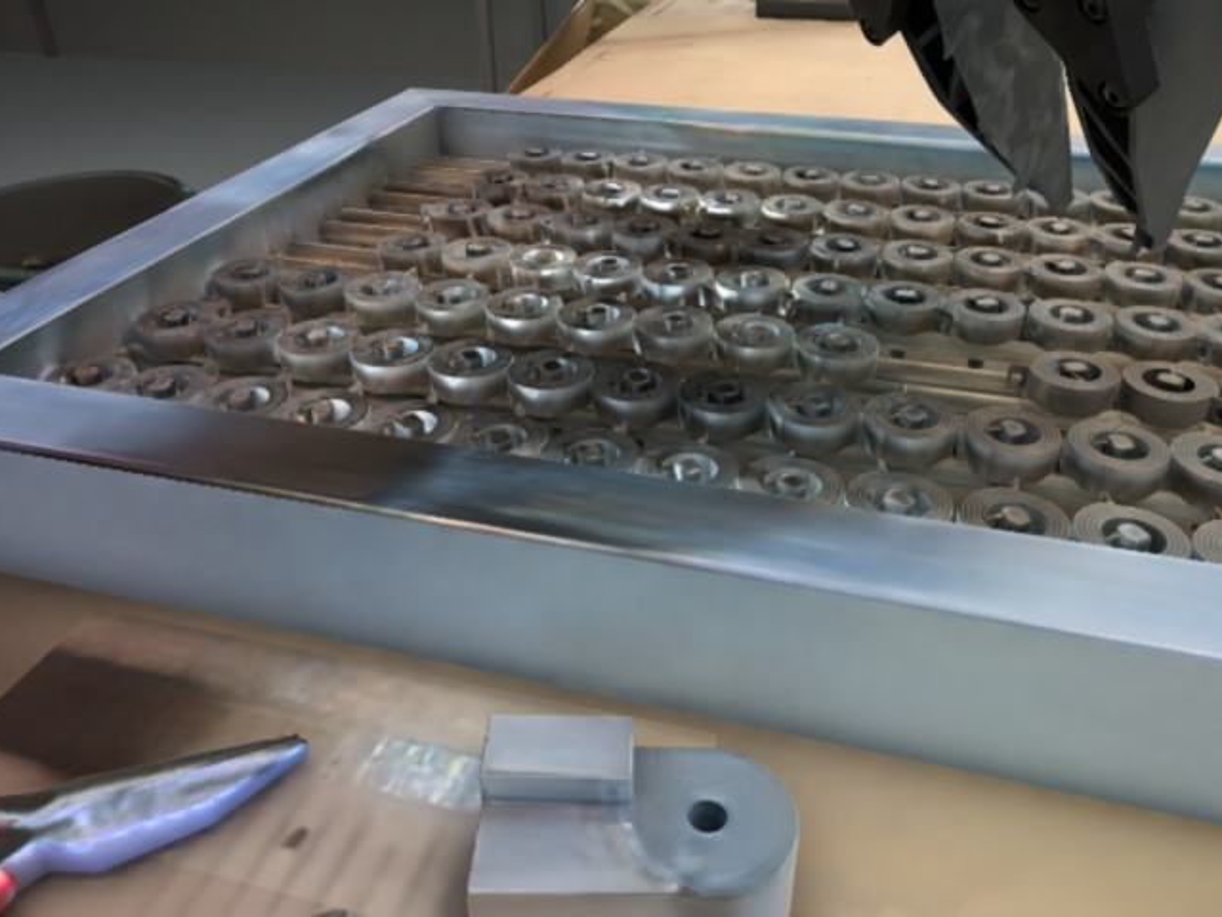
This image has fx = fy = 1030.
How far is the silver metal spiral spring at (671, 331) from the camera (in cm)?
28.1
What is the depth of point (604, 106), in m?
0.430
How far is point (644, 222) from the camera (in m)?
0.341
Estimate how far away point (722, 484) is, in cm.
21.3
